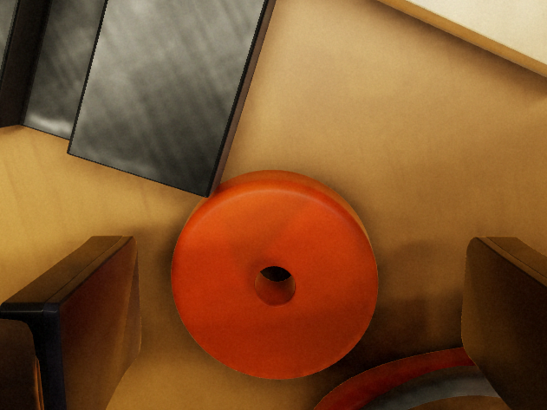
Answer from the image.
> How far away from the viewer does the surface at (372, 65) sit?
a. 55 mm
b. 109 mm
b
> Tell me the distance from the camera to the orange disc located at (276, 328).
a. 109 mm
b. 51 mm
a
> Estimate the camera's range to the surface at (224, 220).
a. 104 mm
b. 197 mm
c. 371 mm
a
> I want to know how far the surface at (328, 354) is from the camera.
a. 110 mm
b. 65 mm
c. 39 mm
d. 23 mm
a
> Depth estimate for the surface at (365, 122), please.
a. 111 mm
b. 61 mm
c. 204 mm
a
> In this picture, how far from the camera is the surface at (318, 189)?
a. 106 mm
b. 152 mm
a
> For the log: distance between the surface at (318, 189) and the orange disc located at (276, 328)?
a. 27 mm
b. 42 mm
a
